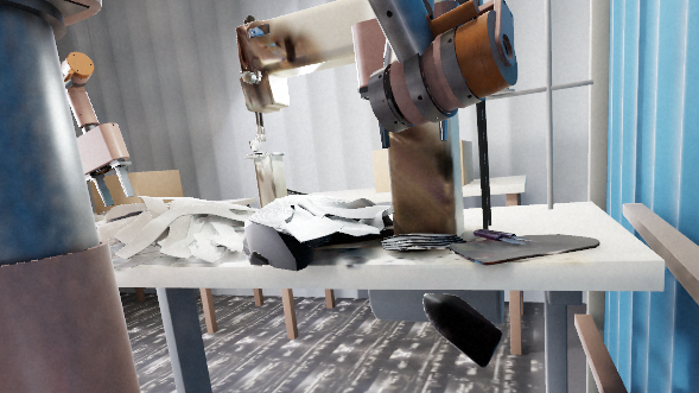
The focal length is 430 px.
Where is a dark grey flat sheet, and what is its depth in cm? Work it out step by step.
Location: (546, 243)
Edge pixels: (458, 256), (593, 237)
Size in the image = √((593 - 458)² + (256 - 237)²) = 136 px
True size ≈ 19.2 cm
Distance = focal length · true size / size in the image = 430 · 19.2 / 136 = 60.7 cm
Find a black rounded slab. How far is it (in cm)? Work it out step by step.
Location: (453, 324)
Edge pixels: (424, 294), (494, 351)
Size in the image = √((494 - 424)² + (351 - 294)²) = 90 px
True size ≈ 11.7 cm
Distance = focal length · true size / size in the image = 430 · 11.7 / 90 = 55.9 cm
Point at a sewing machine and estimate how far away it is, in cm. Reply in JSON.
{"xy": [296, 32], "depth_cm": 73.4}
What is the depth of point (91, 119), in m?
1.017
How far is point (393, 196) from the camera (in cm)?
72.0
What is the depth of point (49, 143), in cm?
47.9
